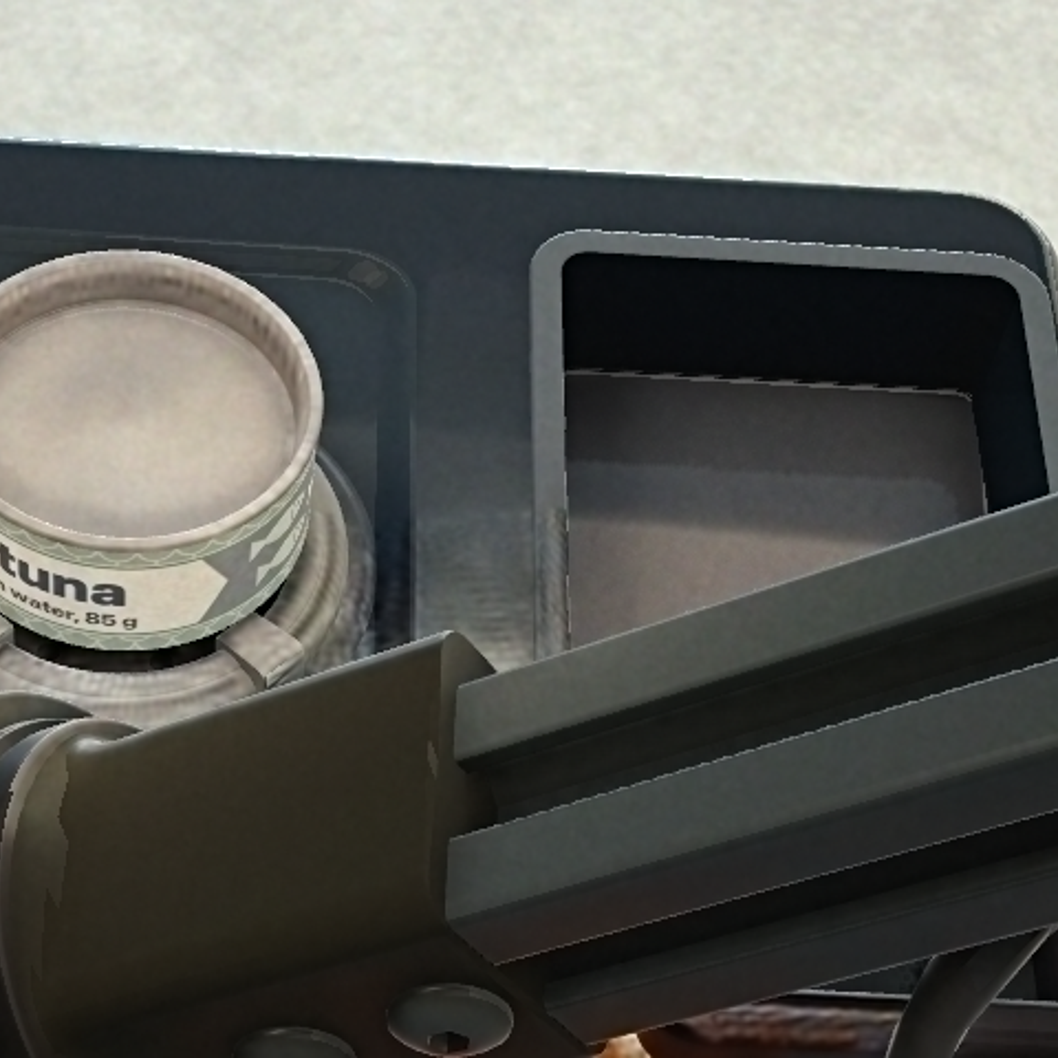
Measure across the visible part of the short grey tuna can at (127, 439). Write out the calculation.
True size ≈ 7.2 cm
Endpoints: (81, 253), (178, 645)
Apparent size = sqrt((178 - 81)^2 + (645 - 253)^2) = 404 px
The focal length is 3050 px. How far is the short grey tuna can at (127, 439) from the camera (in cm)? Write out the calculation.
Depth = focal length * true size / apparent size = 3050 * 7.2 / 404 = 54.4 cm
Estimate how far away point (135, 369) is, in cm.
53.4
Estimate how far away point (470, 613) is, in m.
0.543
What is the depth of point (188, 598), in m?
0.515
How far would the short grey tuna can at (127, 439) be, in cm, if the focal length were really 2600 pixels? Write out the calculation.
Depth = focal length * true size / apparent size = 2600 * 7.2 / 404 = 46.3 cm
